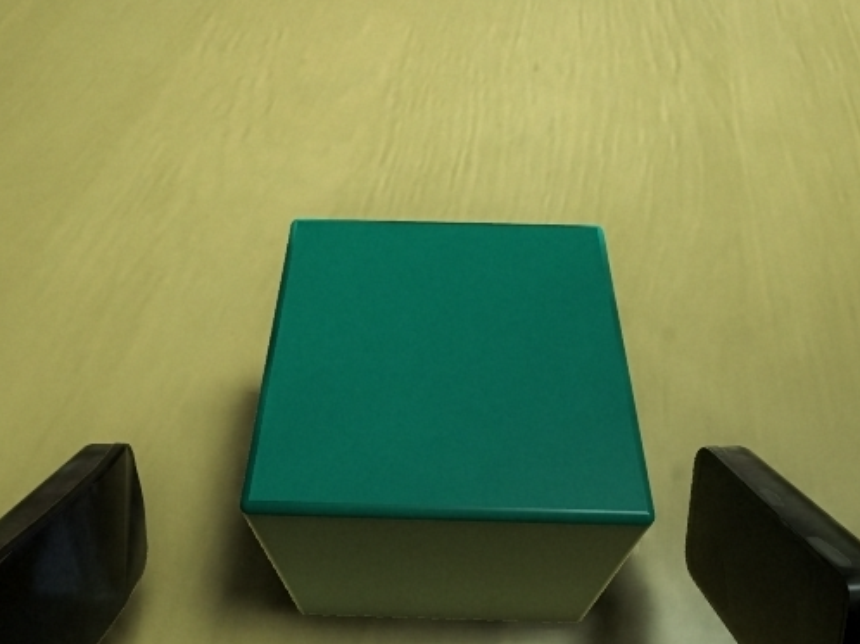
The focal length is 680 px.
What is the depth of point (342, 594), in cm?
11.1
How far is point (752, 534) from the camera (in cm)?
8.8
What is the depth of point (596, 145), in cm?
19.6
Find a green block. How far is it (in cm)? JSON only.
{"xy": [470, 475], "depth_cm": 8.4}
